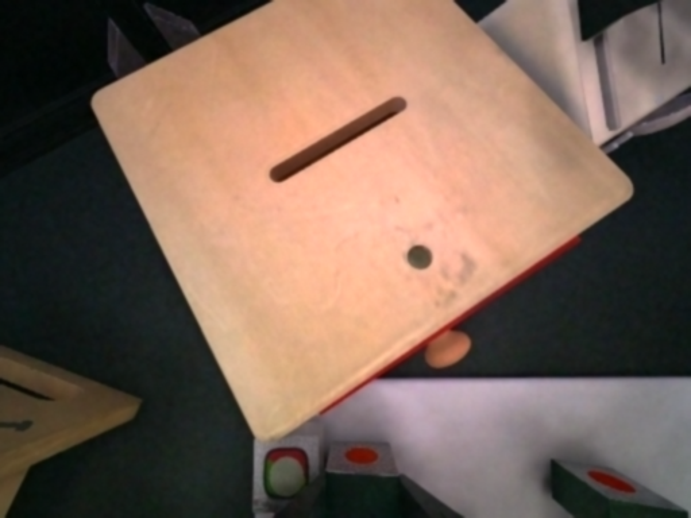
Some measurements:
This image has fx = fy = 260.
Prompt: Given the spot at (12, 424) and the wooden box at pixel (302, 288), return the one closer to the camera.
Response: It looks like the wooden box at pixel (302, 288) is nearer.

Prompt: Given the spot at (45, 236) and the spot at (444, 444), return the one closer to the camera.
Response: It looks like the spot at (444, 444) is nearer.

Prompt: Given the spot at (284, 255) and the spot at (128, 475), return the one closer to the camera.
Response: It looks like the spot at (284, 255) is nearer.

Prompt: Given the spot at (378, 358) and the spot at (80, 426), return the one closer to the camera.
Response: It looks like the spot at (378, 358) is nearer.

